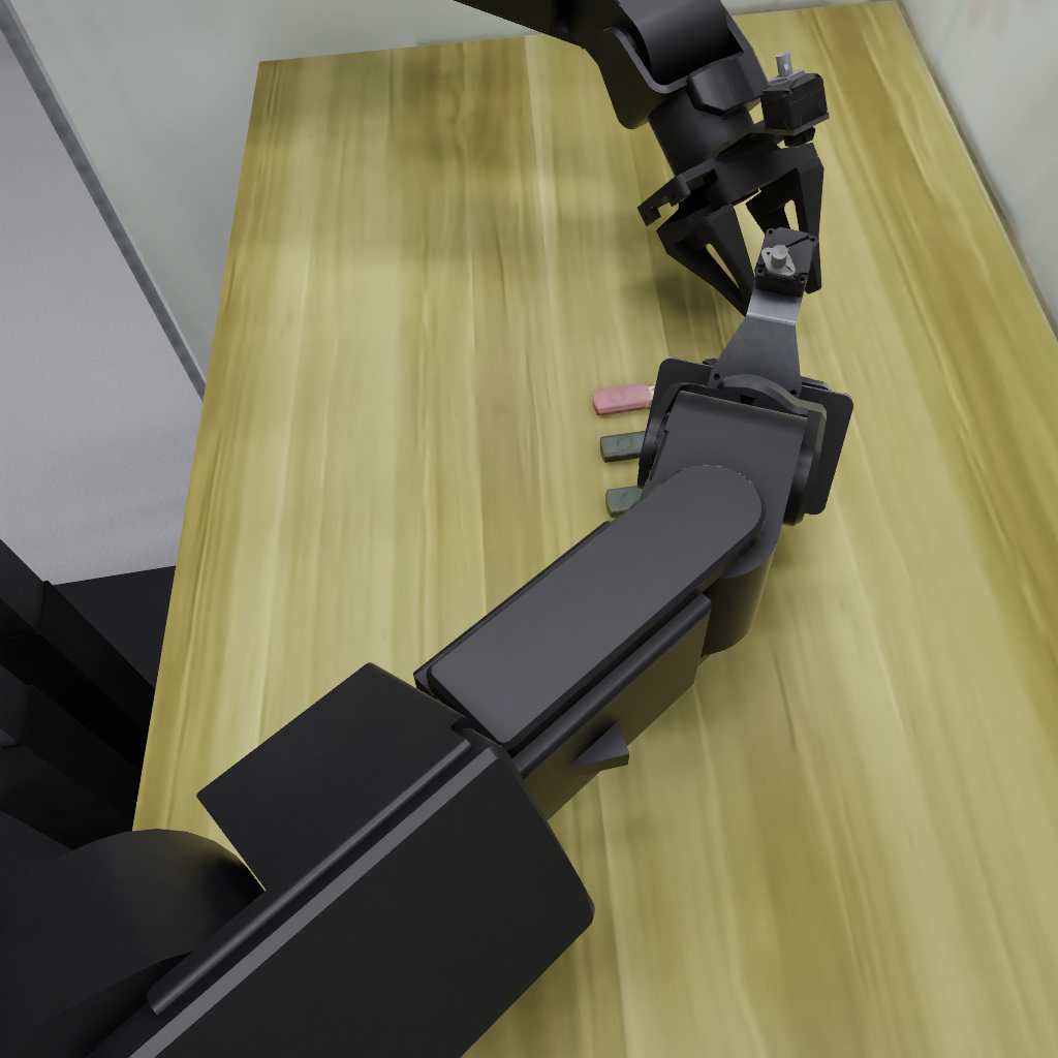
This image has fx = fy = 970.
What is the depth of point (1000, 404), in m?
0.64
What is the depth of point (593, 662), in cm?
33.5
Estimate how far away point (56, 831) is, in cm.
88.1
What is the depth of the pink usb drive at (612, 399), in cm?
66.5
